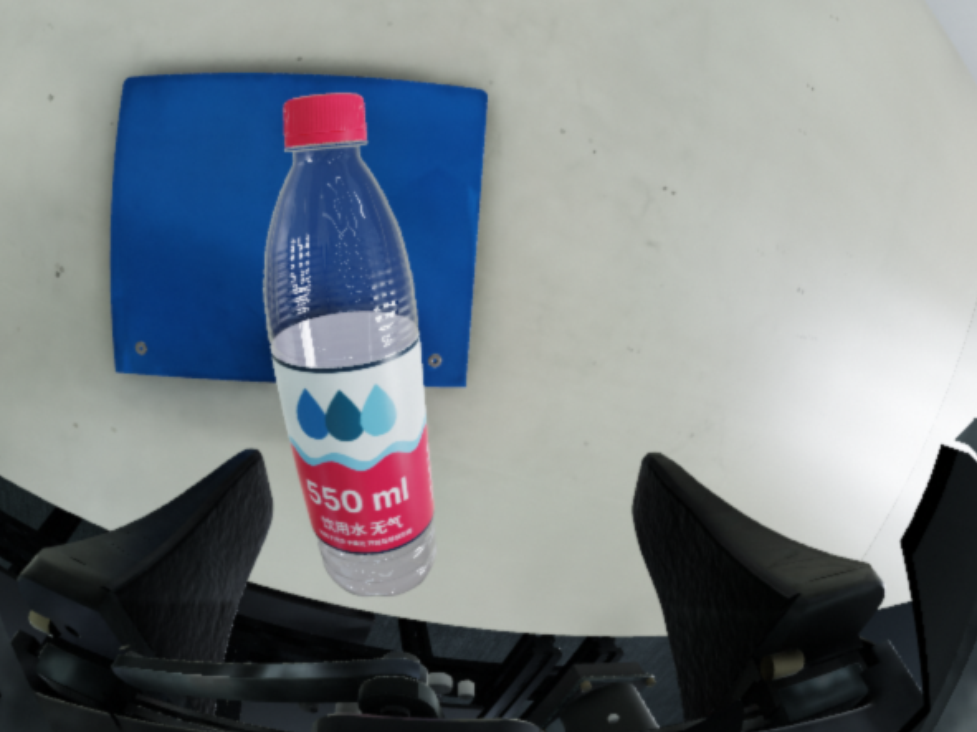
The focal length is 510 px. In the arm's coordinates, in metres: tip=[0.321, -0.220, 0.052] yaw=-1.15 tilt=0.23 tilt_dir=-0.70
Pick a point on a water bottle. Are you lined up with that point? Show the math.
Water bottle: at (374, 400)
Where the gripper would land: (417, 379)
Offset right in the picture ≈ -0.018 m
Offset up in the picture ≈ -0.002 m
Picture right, in the arm's axes = (cos(yaw), sin(yaw)) = (cos(-1.15), sin(-1.15)) = (0.408, -0.913)
Picture up, in the arm's axes = (-sin(yaw), cos(yaw)) = (0.913, 0.408)
Move = offset right · picture right + offset up · picture up = -0.018 · (0.408, -0.913) + (-0.002) · (0.913, 0.408) = (-0.009, 0.016) m
Goal = tip + move = (0.321, -0.220) + (-0.009, 0.016) = (0.312, -0.204) m
Length of the move = √((-0.009)² + 0.016²) = 0.018 m
Lined up (within 0.02 m)? 0.018 < 0.02, so yes
